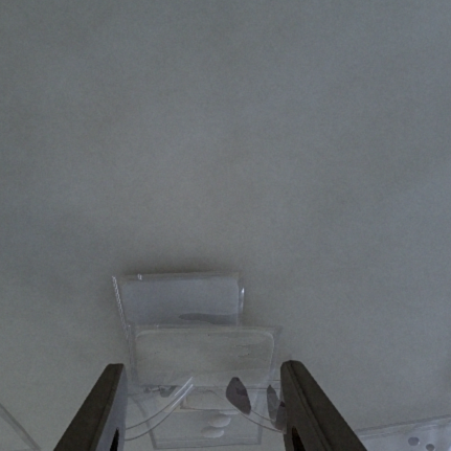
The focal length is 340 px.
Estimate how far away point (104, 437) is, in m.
0.072
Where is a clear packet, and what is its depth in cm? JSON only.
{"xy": [267, 410], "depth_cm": 9.3}
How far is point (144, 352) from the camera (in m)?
0.099
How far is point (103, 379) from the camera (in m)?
0.088
